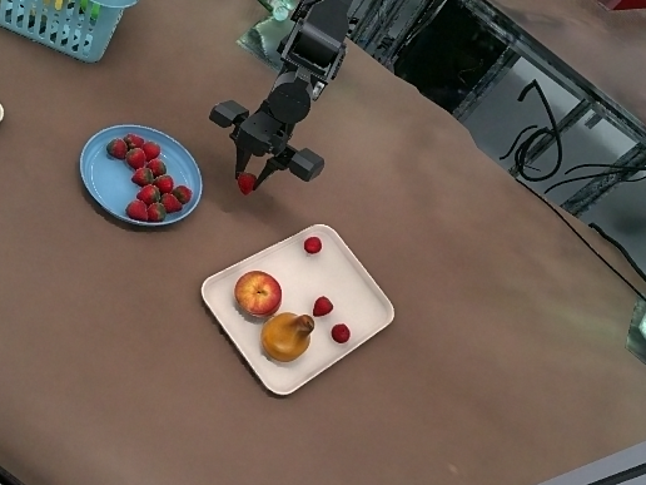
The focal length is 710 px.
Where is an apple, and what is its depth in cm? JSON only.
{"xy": [252, 292], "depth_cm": 109.0}
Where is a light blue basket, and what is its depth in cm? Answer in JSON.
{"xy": [108, 16], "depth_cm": 115.7}
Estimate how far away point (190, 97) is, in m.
1.32
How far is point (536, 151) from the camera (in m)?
2.21
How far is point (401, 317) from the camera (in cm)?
126.0
